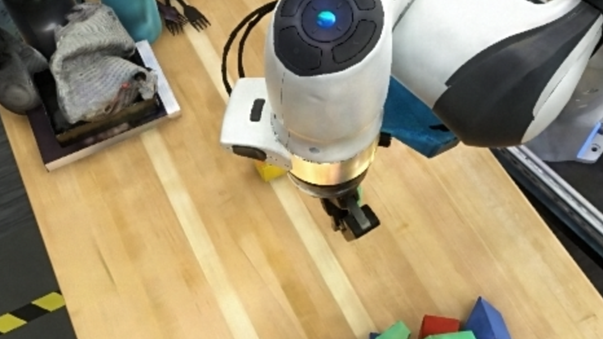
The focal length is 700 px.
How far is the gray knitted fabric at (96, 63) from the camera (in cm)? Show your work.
Real size ≈ 16.0 cm
Opposite edges: (71, 8), (118, 112)
Size in the image = √((118 - 71)² + (112 - 8)²) = 114 px
Distance = focal length · real size / size in the image = 700 · 16.0 / 114 = 98.2 cm
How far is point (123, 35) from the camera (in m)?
0.970
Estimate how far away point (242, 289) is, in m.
0.885
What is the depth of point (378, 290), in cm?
86.8
